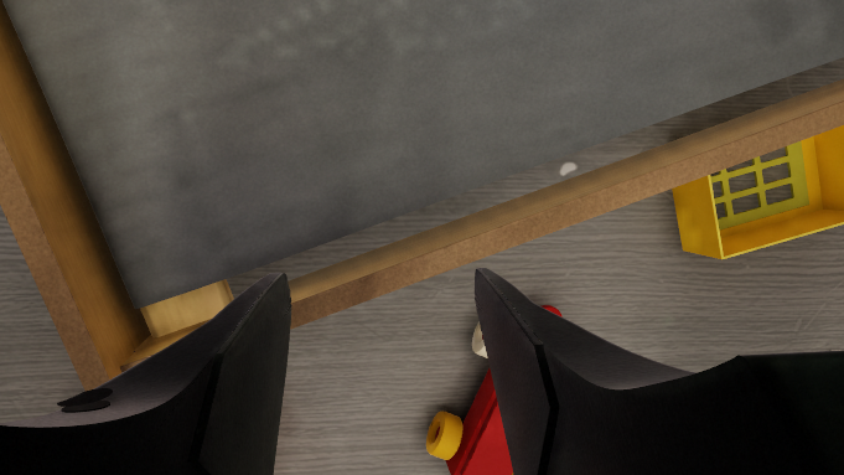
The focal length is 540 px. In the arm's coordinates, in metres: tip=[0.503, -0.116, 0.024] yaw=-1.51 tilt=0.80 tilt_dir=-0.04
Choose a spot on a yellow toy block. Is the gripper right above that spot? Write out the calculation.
Yellow toy block: at (816, 175)
Spot straight below the gripper: (360, 226)
Gap right in the image: about 0.284 m
Gap up in the image: about 0.005 m
Image right, in the arm's axes = (cos(yaw), sin(yaw)) = (cos(-1.51), sin(-1.51)) = (0.061, -0.998)
Image up, in the arm's axes = (-sin(yaw), cos(yaw)) = (0.998, 0.061)
Move = gap right * image right + gap up * image up = 0.284 * (0.061, -0.998) + 0.005 * (0.998, 0.061) = (0.022, -0.283) m
Target = tip + move = (0.503, -0.116) + (0.022, -0.283) = (0.525, -0.399) m
Length of the move = sqrt(0.022^2 + (-0.283)^2) = 0.284 m
Lined up (within 0.02 m)? 0.284 >= 0.02, so no
